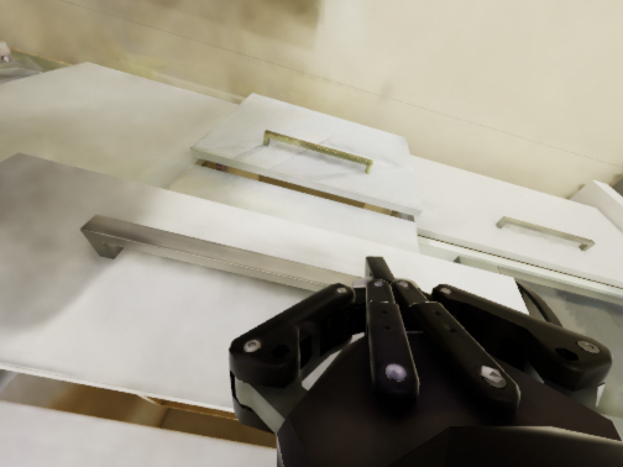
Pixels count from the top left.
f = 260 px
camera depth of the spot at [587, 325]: 449 millimeters.
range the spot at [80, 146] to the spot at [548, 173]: 1276 millimeters.
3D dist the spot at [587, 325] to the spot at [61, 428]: 754 millimeters.
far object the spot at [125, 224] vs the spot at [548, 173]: The spot at [548, 173].
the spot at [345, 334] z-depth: 118 millimeters.
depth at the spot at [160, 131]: 571 millimeters.
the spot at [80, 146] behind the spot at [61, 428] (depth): 267 millimeters.
